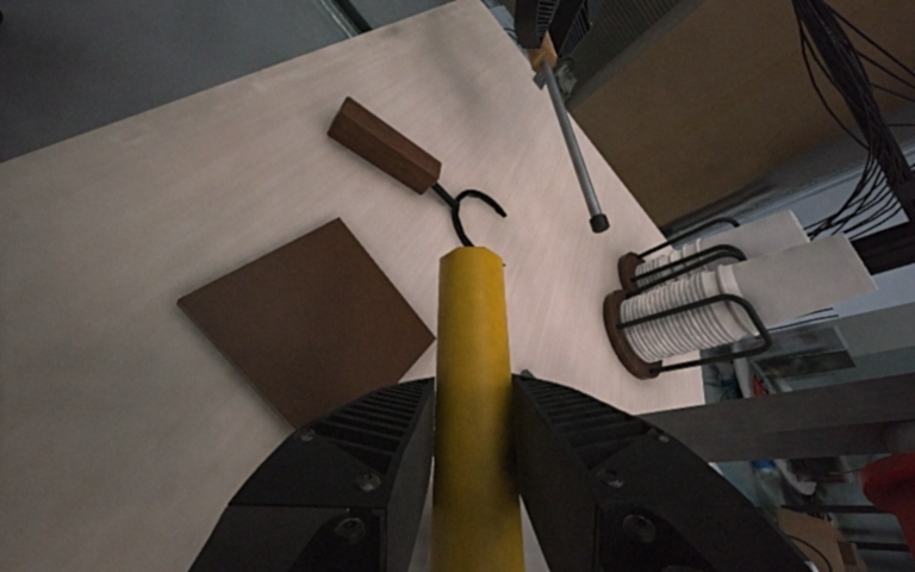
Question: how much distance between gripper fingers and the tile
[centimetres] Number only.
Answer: 11.6

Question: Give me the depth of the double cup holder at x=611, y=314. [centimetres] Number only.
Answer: 41.5

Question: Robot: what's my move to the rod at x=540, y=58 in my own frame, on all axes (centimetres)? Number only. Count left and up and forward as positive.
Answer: (-6.5, +21.8, +21.5)

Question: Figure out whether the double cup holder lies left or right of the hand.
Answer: right

